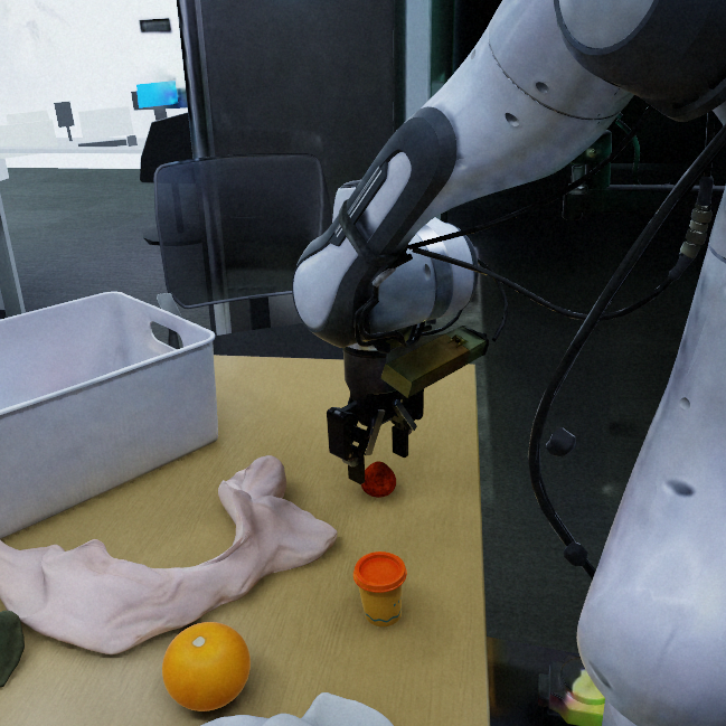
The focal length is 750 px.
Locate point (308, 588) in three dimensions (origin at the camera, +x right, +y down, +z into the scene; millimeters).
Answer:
(-57, 234, 772)

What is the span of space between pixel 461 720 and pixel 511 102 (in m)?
0.487

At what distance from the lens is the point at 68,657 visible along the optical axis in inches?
27.16

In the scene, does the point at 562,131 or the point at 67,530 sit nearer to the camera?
the point at 562,131

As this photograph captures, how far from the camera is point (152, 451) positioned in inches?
38.08

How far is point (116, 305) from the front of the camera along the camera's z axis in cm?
115.9

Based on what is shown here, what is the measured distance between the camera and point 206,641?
0.624 m

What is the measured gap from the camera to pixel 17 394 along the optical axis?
1.080 metres

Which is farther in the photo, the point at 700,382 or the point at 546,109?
the point at 546,109

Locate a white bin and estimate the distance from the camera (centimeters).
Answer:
(46, 404), 83.6 centimeters

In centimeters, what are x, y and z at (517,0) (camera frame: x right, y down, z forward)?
(9.7, -22.8, 47.4)

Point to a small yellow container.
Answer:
(383, 605)

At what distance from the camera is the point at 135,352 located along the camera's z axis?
1168 mm

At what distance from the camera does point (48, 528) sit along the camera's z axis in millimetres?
871

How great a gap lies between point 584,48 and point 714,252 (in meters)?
0.121

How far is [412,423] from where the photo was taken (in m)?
0.909

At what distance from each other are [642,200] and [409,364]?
0.927ft

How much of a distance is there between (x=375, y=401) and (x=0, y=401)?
57.3 centimetres

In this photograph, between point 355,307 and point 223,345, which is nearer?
point 355,307

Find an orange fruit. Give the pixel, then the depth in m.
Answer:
[196,670], 0.605 m
